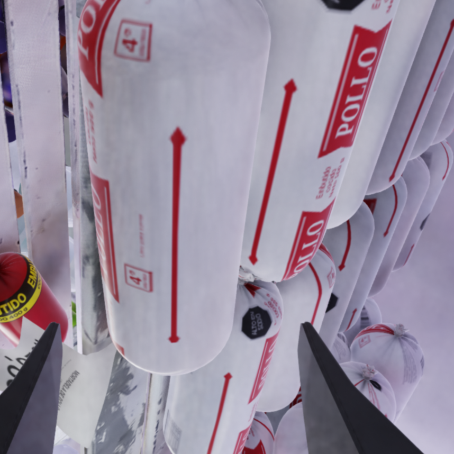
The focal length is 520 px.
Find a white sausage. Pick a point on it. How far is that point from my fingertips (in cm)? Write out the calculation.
Where the fingertips would meet: at (180, 337), depth ≈ 16.5 cm
White sausage: at (171, 317), depth ≈ 21.2 cm
Ahead = object depth - fingertip depth = 21.2 - 16.5 = 4.7 cm
Right of the fingertips ≈ -0.3 cm
Down from the fingertips ≈ 0.3 cm
Distance = sqrt(ahead^2 + right^2 + down^2) = sqrt(4.7^2 + (-0.3)^2 + 0.3^2) = 4.7 cm
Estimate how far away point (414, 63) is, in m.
0.315
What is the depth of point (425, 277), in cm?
67.3
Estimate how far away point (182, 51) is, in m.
0.143
